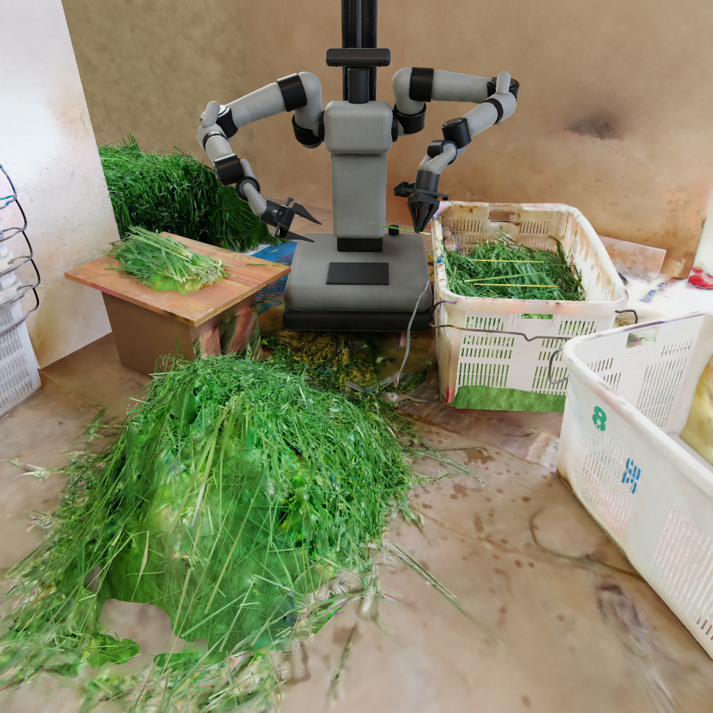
The depth of the translucent twisted strip near 388,379 is 1.8 m.
The white plastic crate near 600,278 sits 1.7 m from the camera.
The z-distance from the camera to the spot at pixel 697,367 is 1.5 m.
The picture puts the spot at pixel 513,366 at a depth of 1.6 m.
The depth at the spot at pixel 333,520 is 1.3 m.
The depth at the spot at pixel 176,252 is 1.8 m.
The distance separating the translucent twisted strip near 388,379 and the white plastic crate near 600,278 is roughly 0.7 m.
The nearer to the camera, of the spot at pixel 569,248 and the spot at pixel 287,624, is the spot at pixel 287,624.
